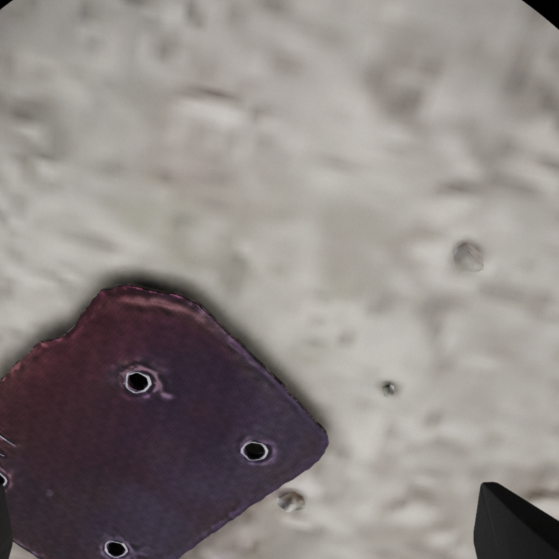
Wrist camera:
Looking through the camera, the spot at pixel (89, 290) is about 34.9 cm away.
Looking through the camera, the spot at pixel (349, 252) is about 33.1 cm away.
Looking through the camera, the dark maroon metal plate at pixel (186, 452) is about 37.8 cm away.
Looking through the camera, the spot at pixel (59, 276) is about 34.7 cm away.
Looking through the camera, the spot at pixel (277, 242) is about 33.1 cm away.
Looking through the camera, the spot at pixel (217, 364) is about 35.2 cm away.
